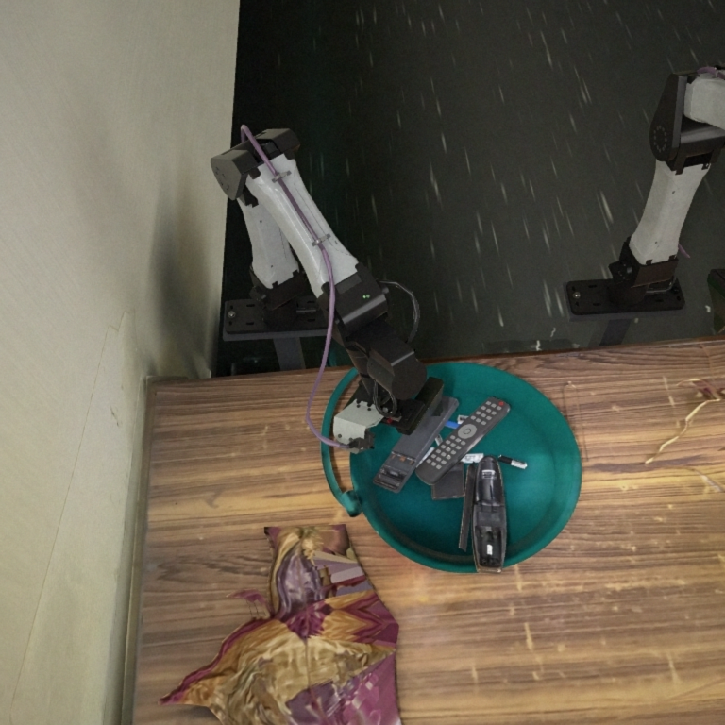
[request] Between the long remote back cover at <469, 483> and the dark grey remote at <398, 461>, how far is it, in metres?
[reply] 0.116 m
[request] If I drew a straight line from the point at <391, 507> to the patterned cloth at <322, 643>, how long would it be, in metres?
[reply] 0.233 m
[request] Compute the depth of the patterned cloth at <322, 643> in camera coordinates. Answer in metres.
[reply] 1.058 m
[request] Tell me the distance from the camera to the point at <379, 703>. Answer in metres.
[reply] 1.032 m
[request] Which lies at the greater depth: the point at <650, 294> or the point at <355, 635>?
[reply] the point at <650, 294>
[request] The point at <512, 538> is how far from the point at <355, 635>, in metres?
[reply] 0.280 m
